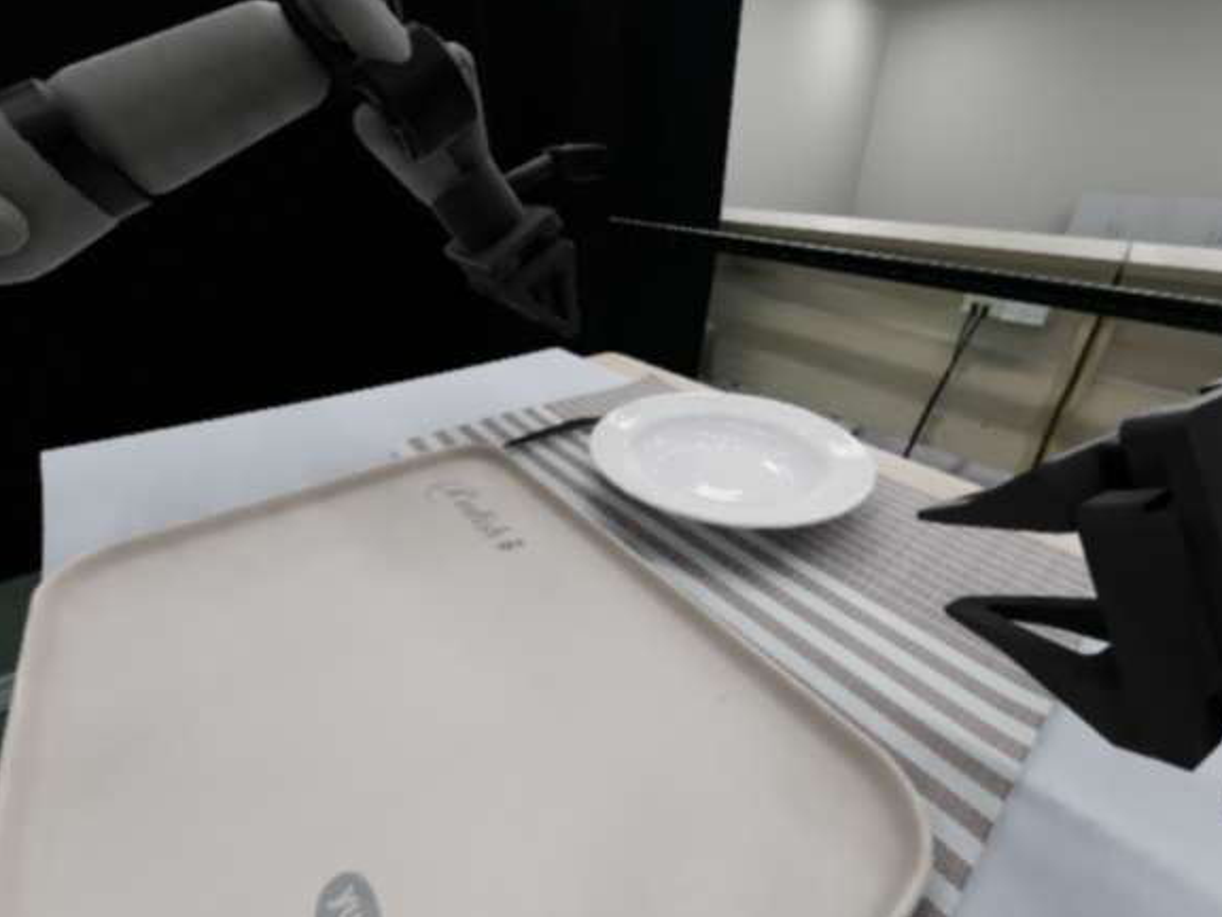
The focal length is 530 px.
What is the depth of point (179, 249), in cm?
116.6
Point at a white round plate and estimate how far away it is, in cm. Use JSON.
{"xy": [775, 442], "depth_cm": 45.3}
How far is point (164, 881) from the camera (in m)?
0.176
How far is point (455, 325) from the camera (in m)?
1.624
